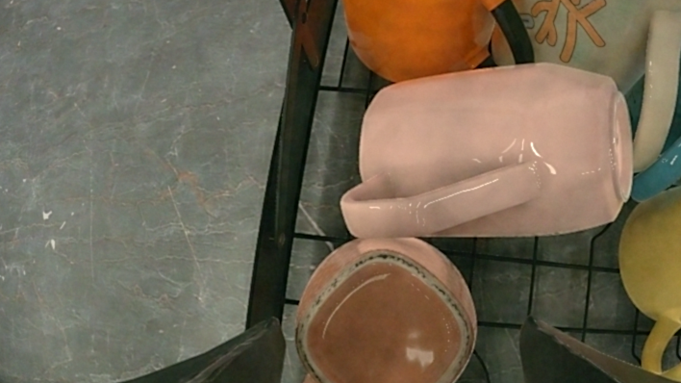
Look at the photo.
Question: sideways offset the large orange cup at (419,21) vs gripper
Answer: Right by 8mm

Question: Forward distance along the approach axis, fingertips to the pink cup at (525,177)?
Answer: Approximately 50mm

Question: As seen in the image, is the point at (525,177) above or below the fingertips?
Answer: Above

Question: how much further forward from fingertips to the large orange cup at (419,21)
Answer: Approximately 122mm

